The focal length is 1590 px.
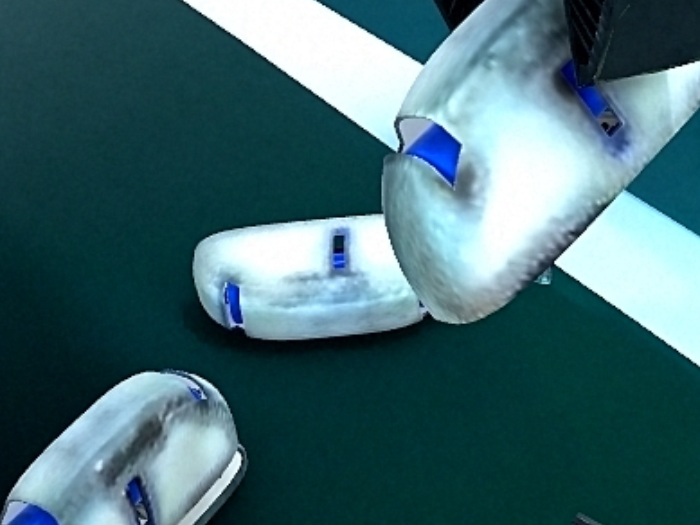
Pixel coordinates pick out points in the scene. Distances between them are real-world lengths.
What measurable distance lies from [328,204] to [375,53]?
141mm

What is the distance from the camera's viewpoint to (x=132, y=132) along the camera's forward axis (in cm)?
70.2

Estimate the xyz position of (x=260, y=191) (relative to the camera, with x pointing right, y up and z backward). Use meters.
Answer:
(-0.036, 0.029, -0.643)

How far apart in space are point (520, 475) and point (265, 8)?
39.3 centimetres

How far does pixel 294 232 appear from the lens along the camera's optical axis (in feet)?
1.82

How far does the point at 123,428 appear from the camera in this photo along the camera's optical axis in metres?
0.45

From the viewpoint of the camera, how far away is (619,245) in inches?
22.83

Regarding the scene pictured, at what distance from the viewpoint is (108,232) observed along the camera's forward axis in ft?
2.07

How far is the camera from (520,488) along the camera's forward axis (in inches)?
18.60

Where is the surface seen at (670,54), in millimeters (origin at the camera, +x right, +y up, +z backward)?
(57, 37, -281)

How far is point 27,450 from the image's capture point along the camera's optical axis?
20.45 inches

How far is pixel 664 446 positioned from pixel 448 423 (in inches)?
2.70

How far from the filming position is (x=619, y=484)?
468 mm

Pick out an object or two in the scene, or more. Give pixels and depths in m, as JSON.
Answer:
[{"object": "white shell", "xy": [193, 439], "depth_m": 0.470}]
